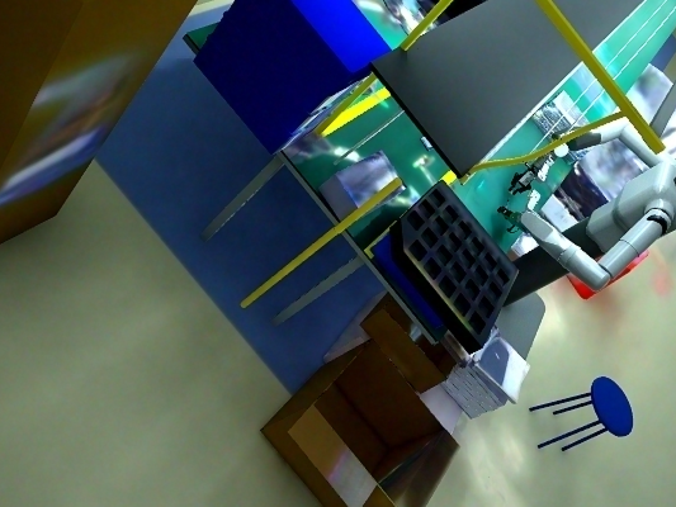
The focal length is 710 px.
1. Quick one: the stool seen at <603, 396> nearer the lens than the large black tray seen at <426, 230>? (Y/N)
N
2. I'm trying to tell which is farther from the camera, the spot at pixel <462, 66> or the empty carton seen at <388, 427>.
the empty carton seen at <388, 427>
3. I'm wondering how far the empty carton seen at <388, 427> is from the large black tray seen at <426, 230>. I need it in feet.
Best guess: 2.9 ft.
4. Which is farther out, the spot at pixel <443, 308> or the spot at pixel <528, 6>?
The spot at pixel <528, 6> is the farther one.
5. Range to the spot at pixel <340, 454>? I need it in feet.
I'd estimate 7.4 ft.
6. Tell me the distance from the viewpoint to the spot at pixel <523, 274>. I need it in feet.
10.2 ft, roughly.
